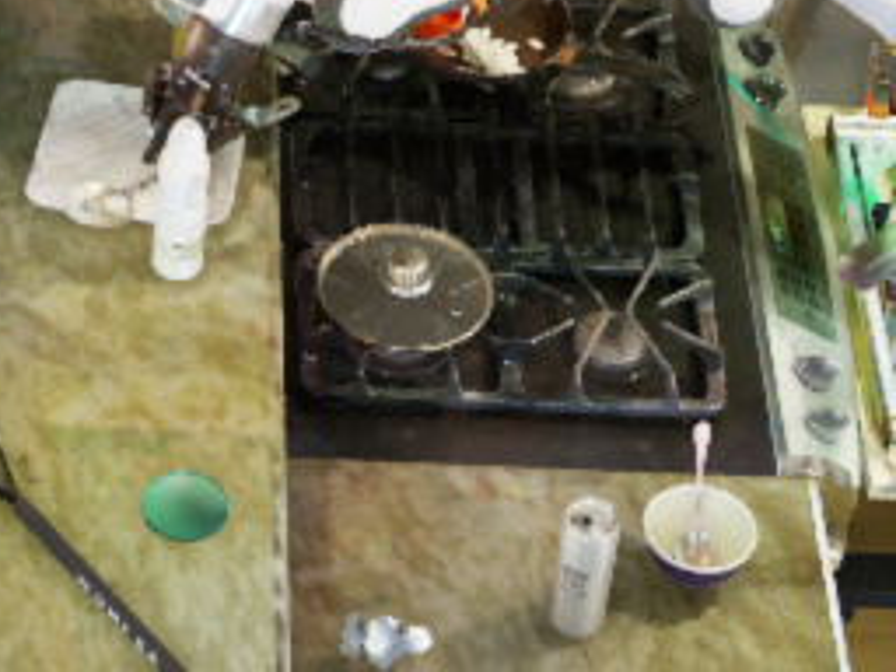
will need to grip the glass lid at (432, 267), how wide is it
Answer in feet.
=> 0.6
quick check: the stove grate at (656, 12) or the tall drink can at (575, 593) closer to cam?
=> tall drink can
